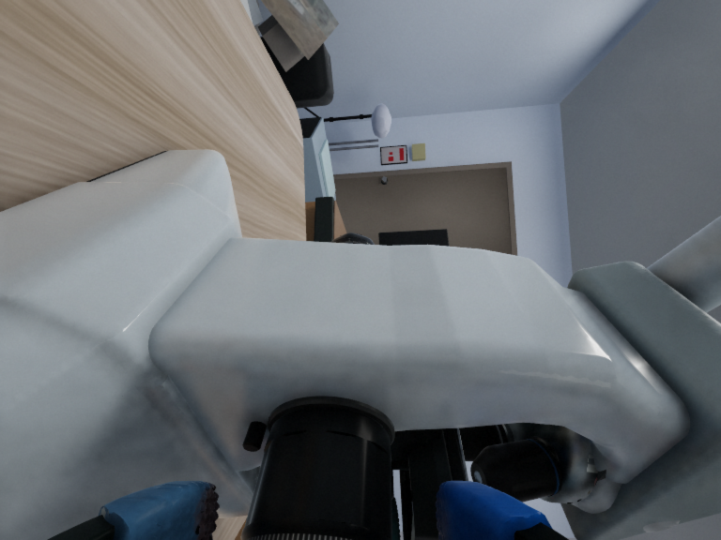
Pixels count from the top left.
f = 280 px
sideways offset of the spot at pixel (373, 416) from fingertips	Right: 1.4 centimetres
camera depth of the spot at pixel (373, 416)	9.6 centimetres
the spot at pixel (689, 504) side relative to gripper (left/right)	Right
Vertical direction from the gripper axis to the spot at pixel (373, 416) in wrist view	Up
vertical error from the gripper's centerline to the spot at pixel (621, 429), wrist view	Up: 1.5 centimetres
remaining stroke from the gripper tips to the spot at pixel (621, 429)	1.5 centimetres
L/R of the spot at pixel (621, 429) w.r.t. gripper	Right
